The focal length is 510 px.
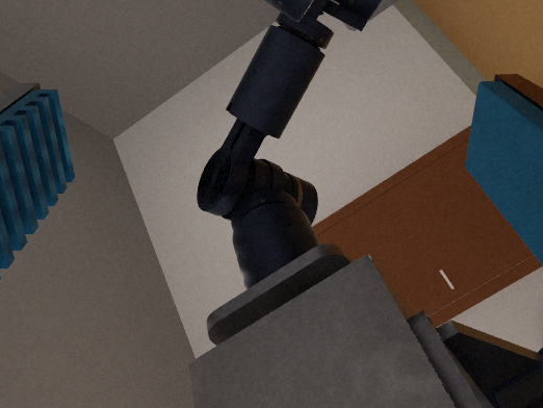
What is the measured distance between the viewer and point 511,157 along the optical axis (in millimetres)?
72

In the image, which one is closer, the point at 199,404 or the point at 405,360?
the point at 405,360

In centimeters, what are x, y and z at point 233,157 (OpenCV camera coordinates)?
(-5.0, -6.2, 66.2)

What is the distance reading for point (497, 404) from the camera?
0.434 metres

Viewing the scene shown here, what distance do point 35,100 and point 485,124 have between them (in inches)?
2.74

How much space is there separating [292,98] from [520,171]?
1.913 ft

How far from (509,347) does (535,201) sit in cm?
43.9

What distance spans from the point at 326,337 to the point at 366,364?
4.4 cm

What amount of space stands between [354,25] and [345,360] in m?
0.418

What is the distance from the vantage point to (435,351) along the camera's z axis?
39.2 centimetres

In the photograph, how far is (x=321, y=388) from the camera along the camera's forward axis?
41.5 centimetres

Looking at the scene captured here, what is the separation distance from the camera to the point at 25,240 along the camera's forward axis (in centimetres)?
7.1

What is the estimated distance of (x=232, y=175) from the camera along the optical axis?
2.129 ft

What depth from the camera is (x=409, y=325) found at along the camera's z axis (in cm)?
41.3

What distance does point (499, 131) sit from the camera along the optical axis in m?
0.075

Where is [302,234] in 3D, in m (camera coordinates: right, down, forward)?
(0.035, 0.034, 0.596)

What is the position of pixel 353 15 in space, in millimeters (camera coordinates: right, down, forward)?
(103, -241, 635)

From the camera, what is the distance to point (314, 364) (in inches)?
16.93
